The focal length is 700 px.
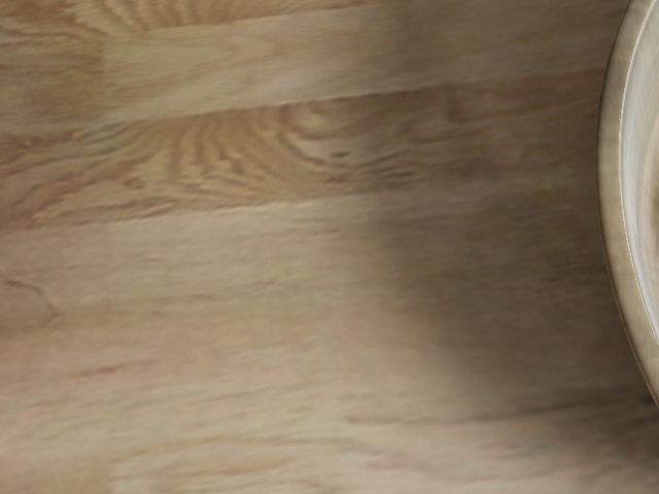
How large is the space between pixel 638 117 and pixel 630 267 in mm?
67

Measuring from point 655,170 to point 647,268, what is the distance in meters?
0.04

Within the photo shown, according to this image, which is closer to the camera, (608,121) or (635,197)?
(608,121)

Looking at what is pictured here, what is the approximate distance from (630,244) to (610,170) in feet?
0.07

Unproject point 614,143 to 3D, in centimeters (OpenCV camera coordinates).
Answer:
(8.5, -3.1, 21.0)

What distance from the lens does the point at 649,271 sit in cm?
24.3

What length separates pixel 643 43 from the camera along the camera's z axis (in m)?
0.23

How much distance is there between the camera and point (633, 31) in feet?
0.72

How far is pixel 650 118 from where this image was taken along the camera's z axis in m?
0.25

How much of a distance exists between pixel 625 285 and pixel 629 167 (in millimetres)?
51

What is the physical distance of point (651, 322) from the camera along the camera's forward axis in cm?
19.8

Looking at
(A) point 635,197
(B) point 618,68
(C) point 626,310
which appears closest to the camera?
(C) point 626,310

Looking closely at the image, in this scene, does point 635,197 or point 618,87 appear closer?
point 618,87

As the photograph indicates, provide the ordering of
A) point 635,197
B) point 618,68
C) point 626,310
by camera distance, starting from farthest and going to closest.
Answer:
point 635,197, point 618,68, point 626,310

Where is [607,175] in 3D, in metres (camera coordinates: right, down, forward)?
(0.082, -0.021, 0.207)

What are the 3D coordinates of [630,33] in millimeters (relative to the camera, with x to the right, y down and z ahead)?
(95, -67, 220)

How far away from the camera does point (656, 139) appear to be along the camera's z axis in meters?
0.26

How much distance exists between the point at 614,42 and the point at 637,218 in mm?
60

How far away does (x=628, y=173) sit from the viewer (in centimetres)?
22.7

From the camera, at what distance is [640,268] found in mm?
229

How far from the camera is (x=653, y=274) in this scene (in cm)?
24.6

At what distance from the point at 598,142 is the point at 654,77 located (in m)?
0.06

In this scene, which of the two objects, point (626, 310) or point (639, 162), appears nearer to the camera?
point (626, 310)
